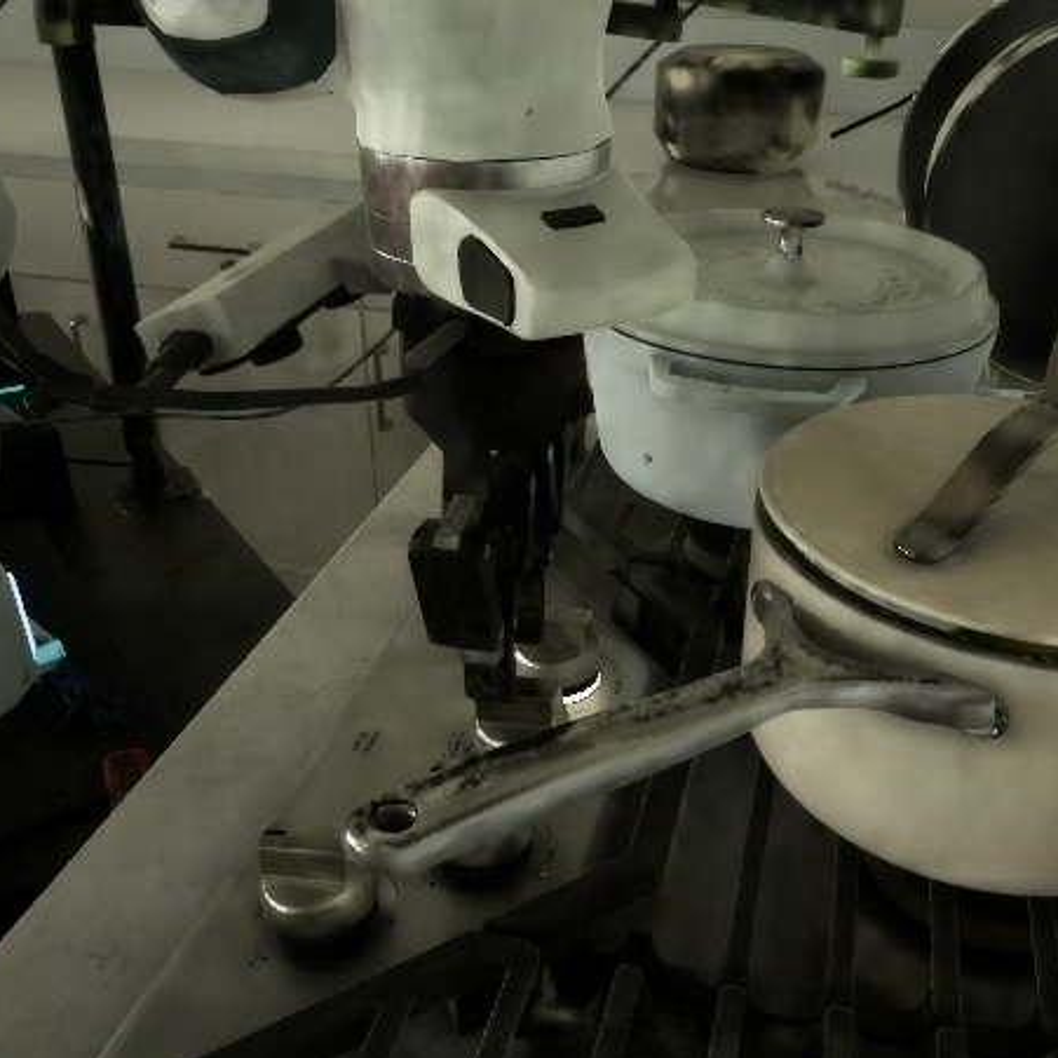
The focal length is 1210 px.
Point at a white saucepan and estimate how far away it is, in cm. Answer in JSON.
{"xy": [829, 721], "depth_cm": 41.8}
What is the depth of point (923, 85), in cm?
106.4
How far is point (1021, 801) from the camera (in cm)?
39.1
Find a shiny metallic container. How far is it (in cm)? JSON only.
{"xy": [770, 109], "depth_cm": 167.5}
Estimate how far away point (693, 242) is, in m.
0.76
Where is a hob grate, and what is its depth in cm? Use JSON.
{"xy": [517, 986], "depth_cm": 39.7}
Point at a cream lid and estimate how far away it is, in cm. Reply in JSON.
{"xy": [953, 550], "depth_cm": 39.9}
